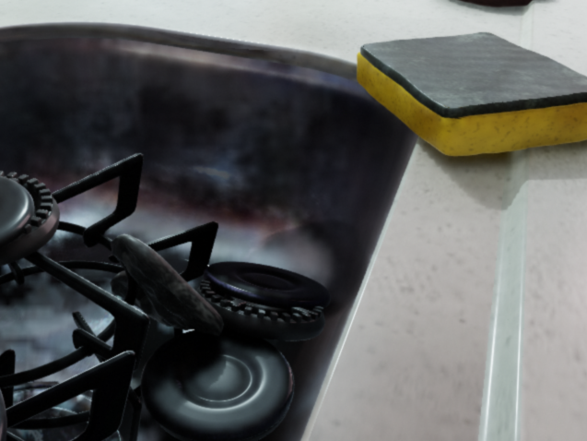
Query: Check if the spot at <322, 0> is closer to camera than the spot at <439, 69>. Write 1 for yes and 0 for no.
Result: 0
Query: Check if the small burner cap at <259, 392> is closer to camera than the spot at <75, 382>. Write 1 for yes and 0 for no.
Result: 0
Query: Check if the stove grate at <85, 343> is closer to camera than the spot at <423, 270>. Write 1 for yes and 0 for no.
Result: 0
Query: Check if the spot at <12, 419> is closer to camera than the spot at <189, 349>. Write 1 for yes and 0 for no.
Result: 1
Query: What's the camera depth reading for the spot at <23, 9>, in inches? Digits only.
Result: 18.1
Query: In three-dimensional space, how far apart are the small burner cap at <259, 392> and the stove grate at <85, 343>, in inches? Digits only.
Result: 3.3
